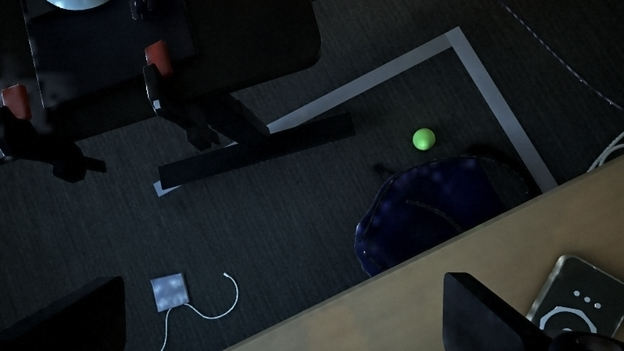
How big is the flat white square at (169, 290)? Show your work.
Actual span ≈ 10.2 cm
Edge pixels: (166, 275), (174, 307)
Span in the image = √((174 − 166)² + (307 − 275)²) = 33 px
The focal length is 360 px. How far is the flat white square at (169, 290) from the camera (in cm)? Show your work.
Depth = focal length × actual span ÷ span in the image = 360 × 10.2 ÷ 33 = 111.3 cm
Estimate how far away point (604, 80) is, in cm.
108.7
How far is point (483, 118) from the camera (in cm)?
111.6
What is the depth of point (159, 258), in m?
1.186
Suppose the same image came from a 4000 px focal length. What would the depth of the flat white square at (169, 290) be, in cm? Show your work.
Depth = focal length × actual span ÷ span in the image = 4000 × 10.2 ÷ 33 = 1236.4 cm
